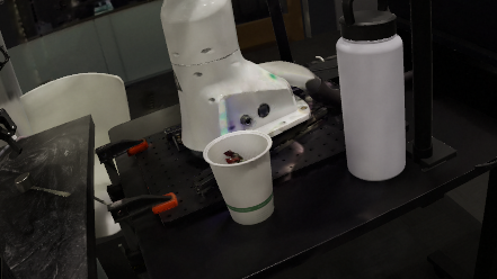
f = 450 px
Q: open gripper how much for the paper cup at pixel (x=249, y=179) in millimetres?
A: approx. 74mm
Q: Which is the more distant of the laptop at pixel (x=461, y=27) and the paper cup at pixel (x=249, y=179)?
A: the laptop
Q: Which lies at the greater depth: the white drinking bottle or the laptop stand?
A: the laptop stand
Q: How far is it from the laptop at pixel (x=461, y=27) over to the laptop stand at pixel (x=495, y=99) in millimetres?
A: approx. 167mm
